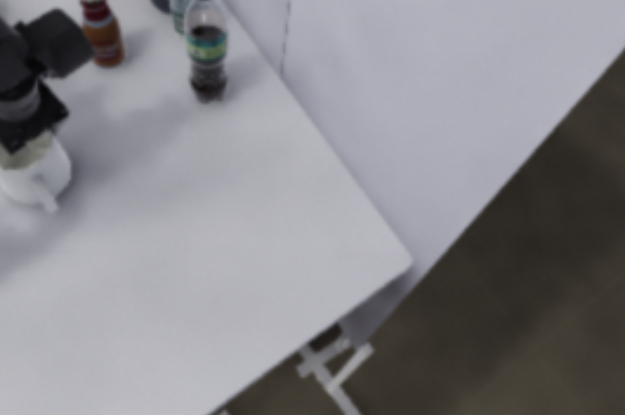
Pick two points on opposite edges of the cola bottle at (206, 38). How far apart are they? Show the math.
Real size ≈ 6.3 cm
Endpoints: (183, 38), (228, 38)
Size in the image = 228 − 183 = 45 px
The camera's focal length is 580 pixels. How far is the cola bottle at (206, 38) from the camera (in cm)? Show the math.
Distance from the camera = focal length × real size ÷ size in the image = 580 × 6.3 ÷ 45 = 81.2 cm
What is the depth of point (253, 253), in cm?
82.9
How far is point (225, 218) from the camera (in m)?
0.851
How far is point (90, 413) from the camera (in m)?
0.699
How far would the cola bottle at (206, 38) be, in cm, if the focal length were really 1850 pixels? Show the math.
Distance from the camera = focal length × real size ÷ size in the image = 1850 × 6.3 ÷ 45 = 259.0 cm
